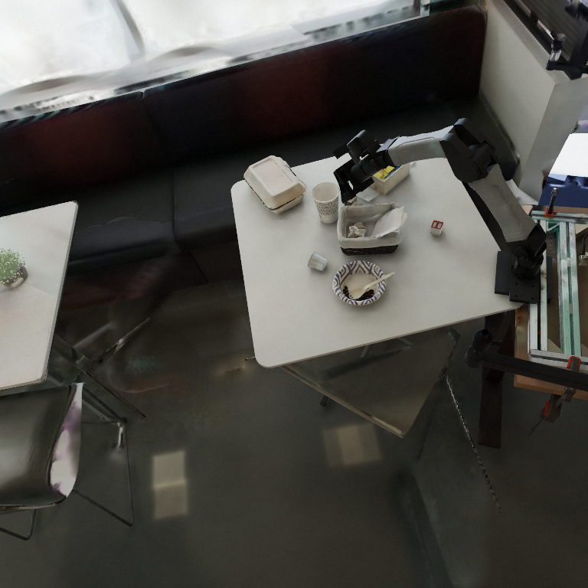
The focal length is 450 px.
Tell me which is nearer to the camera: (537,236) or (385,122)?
(537,236)

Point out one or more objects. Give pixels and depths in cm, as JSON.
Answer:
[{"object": "dark basket", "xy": [366, 252], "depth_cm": 137.0}, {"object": "patterned paper bowl", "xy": [349, 274], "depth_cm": 134.2}, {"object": "lined basket", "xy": [372, 217], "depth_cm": 141.6}, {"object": "takeout container", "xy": [270, 177], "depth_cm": 153.3}, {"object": "patterned paper cup", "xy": [325, 204], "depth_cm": 139.0}]

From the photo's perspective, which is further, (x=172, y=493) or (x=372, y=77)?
(x=372, y=77)

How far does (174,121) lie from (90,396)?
52.56 inches

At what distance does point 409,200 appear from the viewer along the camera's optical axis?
1.472 meters

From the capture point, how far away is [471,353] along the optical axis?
0.882 meters

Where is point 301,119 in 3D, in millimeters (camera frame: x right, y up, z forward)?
(33, 801, 2068)

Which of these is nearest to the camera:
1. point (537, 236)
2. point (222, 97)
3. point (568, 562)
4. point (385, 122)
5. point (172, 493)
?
point (537, 236)

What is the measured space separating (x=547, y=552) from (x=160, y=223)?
1.913 m

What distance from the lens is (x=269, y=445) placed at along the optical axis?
73.11 inches

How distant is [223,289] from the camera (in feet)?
7.650

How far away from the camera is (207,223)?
1.933 m

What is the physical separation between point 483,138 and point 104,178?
1.780 m

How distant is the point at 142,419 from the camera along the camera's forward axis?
1.992m

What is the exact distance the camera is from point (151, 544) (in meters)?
1.735

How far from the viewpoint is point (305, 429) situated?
1.867 meters

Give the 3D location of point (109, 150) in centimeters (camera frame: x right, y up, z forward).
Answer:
(-85.2, 66.1, 207.2)

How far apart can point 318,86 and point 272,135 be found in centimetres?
30.0
